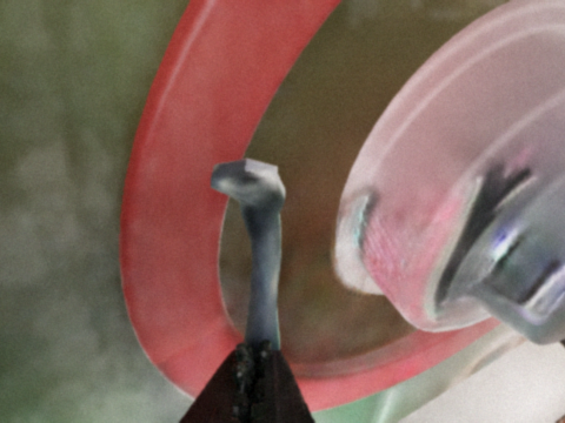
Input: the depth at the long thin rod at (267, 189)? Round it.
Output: 0.07 metres.
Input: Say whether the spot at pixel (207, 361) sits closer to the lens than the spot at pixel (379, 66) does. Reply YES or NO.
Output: NO.
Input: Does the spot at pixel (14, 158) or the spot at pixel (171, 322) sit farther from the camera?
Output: The spot at pixel (171, 322).
